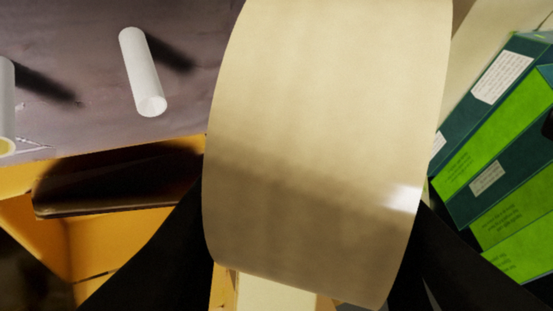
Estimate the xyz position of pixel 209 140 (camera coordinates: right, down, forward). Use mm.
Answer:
(-15, -3, 82)

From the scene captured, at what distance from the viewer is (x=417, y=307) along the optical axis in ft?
0.306

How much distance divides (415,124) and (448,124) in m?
0.756

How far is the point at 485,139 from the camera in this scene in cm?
69.7

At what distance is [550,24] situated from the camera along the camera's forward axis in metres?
0.628

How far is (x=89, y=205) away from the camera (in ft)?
2.082

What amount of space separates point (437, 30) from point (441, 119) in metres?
0.752

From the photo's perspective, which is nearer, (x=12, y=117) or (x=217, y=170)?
(x=217, y=170)

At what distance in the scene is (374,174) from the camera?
7.4 centimetres

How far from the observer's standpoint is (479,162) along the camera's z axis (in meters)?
0.724

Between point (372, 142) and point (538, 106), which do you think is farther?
point (538, 106)

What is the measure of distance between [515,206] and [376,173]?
740mm

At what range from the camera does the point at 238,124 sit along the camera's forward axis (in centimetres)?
8.0

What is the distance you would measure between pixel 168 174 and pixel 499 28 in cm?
62.7

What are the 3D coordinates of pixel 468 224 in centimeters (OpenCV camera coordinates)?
(41.1, 14.9, 79.9)

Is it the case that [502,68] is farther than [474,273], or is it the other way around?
[502,68]

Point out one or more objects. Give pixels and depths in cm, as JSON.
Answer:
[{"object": "beige tape roll", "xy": [294, 84], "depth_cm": 7.8}, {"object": "white tube", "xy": [148, 83], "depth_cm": 35.6}]

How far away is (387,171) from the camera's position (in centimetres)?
7.3
